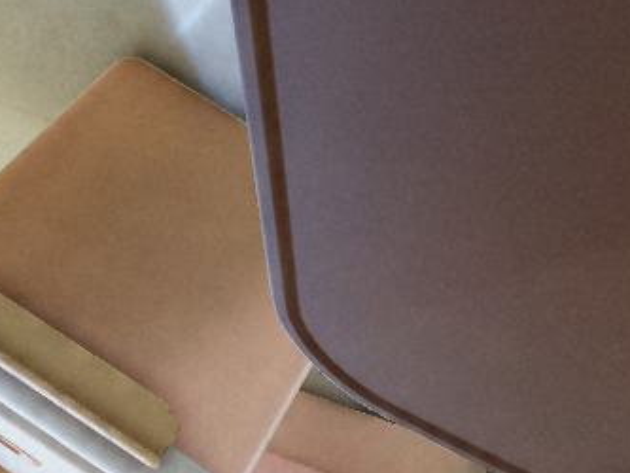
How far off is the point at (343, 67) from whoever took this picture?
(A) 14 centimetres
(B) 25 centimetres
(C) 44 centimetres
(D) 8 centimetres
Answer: (B)
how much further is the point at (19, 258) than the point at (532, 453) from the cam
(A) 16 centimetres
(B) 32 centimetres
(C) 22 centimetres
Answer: (A)
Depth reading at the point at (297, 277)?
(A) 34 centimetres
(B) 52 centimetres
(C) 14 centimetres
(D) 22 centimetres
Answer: (A)
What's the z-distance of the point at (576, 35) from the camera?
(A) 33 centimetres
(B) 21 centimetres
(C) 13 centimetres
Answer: (B)
